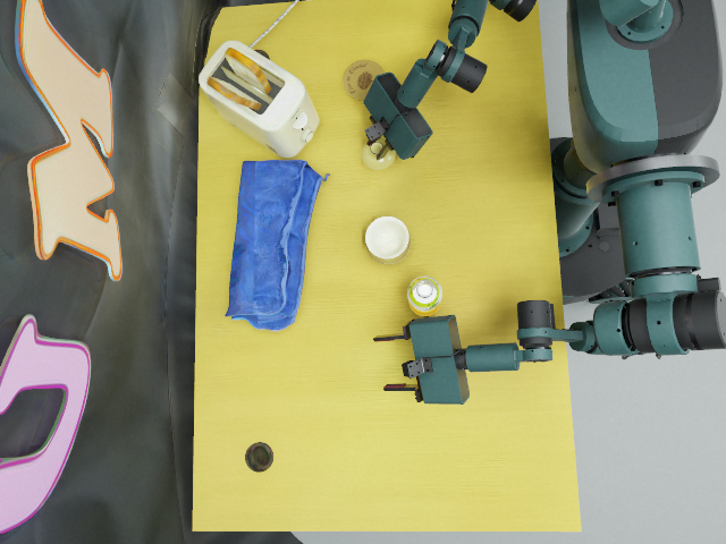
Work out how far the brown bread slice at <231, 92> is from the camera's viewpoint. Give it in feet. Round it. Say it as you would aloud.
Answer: Four feet
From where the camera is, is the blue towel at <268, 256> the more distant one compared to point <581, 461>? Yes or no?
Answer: No
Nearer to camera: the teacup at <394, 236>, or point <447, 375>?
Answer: Point <447, 375>
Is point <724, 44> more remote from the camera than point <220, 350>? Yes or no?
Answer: Yes
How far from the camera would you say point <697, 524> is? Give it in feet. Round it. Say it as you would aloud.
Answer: Six feet
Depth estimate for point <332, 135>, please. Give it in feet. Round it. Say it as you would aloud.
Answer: Five feet
